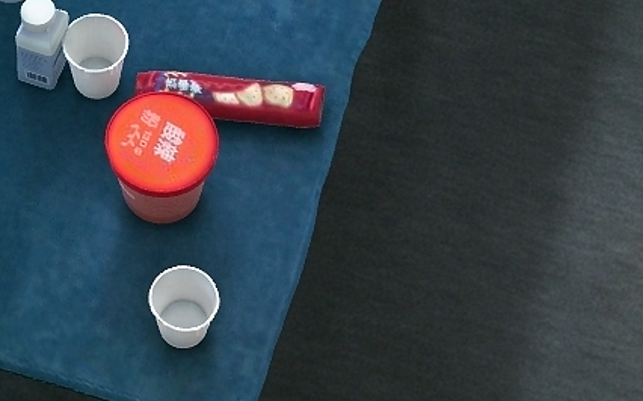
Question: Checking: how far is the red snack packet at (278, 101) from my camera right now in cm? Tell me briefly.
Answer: Roughly 206 cm.

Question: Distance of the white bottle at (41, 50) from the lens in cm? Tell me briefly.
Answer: Depth: 200 cm.

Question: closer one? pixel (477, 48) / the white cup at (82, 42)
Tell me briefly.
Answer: It's the white cup at (82, 42).

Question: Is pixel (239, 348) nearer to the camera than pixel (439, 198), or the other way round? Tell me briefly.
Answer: Pixel (239, 348) is nearer the lens.

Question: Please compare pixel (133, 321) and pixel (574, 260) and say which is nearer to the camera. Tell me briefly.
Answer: Going with pixel (133, 321).

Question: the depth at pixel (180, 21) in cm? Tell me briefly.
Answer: Looks like 213 cm.

